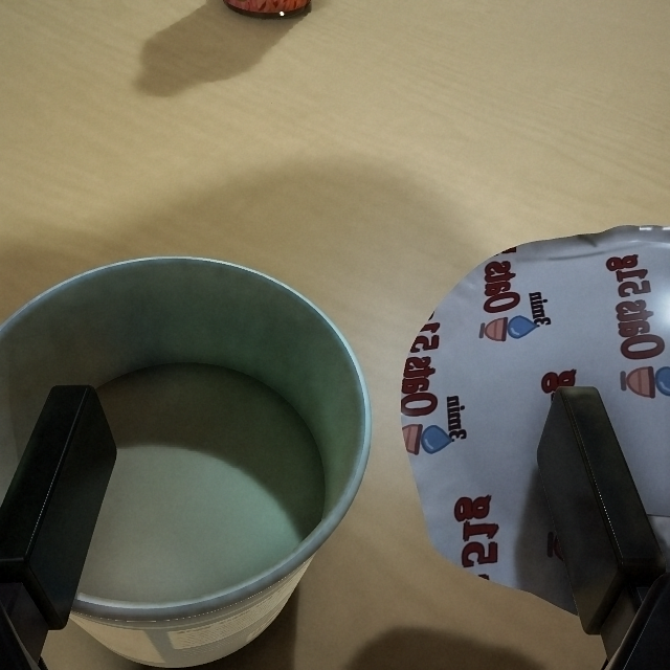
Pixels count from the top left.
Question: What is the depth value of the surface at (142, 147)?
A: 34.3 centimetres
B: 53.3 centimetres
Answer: A

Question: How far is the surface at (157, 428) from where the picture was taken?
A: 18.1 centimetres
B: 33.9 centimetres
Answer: A

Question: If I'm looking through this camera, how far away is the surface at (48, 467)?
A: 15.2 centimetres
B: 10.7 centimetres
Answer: B

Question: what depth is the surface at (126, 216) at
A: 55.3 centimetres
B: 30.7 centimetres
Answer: B

